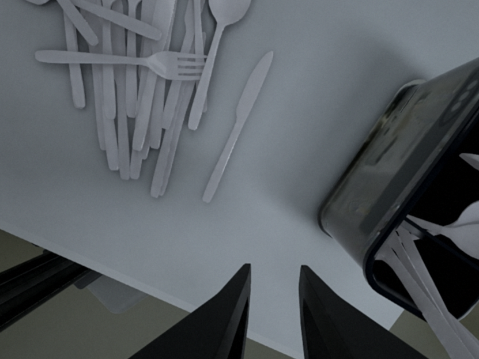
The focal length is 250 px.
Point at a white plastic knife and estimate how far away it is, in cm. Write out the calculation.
Location: (256, 80)
Edge pixels: (204, 201), (267, 52)
Size in pixels = √((267 − 204)² + (201 − 52)²) = 162 px
True size ≈ 16.0 cm
Depth = focal length × true size / size in pixels = 250 × 16.0 / 162 = 24.7 cm
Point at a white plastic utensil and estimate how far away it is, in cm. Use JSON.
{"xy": [98, 98], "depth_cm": 23.6}
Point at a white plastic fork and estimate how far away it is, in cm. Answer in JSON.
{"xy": [108, 79], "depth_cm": 22.8}
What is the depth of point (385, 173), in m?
0.20
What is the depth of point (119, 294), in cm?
86.0
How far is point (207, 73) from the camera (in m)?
0.23
